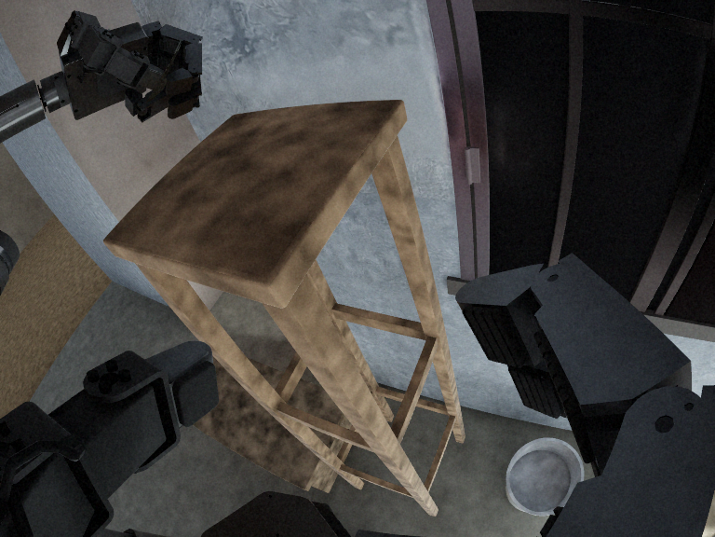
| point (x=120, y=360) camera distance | 0.094m |
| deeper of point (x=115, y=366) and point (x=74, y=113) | point (x=74, y=113) |
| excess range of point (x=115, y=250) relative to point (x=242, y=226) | 0.064m |
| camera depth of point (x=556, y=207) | 0.612m |
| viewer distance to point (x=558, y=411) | 0.102m |
